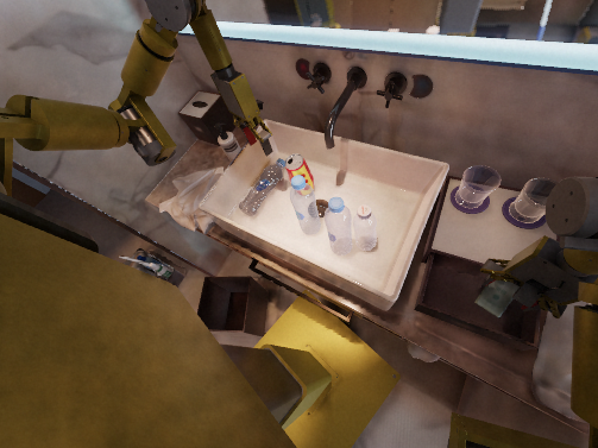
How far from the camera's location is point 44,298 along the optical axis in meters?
0.167

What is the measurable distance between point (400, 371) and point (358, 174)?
97.0cm

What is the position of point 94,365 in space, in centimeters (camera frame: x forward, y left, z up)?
(15.5, 12.3, -8.5)

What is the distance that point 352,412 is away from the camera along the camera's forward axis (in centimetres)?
93.3

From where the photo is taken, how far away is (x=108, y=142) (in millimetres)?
498

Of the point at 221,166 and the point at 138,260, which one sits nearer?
the point at 221,166

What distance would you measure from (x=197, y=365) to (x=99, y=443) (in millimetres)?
133

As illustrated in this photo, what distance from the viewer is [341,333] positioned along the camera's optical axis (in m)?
1.063

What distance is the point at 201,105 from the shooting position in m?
1.106

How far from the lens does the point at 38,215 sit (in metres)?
0.244

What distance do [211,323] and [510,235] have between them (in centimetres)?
129.0

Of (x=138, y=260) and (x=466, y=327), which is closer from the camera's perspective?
(x=466, y=327)

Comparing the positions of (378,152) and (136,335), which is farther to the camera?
(378,152)

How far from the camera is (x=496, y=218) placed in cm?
61.6

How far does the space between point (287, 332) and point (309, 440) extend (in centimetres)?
37.4

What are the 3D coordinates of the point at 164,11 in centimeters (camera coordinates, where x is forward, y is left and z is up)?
(39.7, 20.7, 32.9)

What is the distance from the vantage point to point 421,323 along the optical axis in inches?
24.86
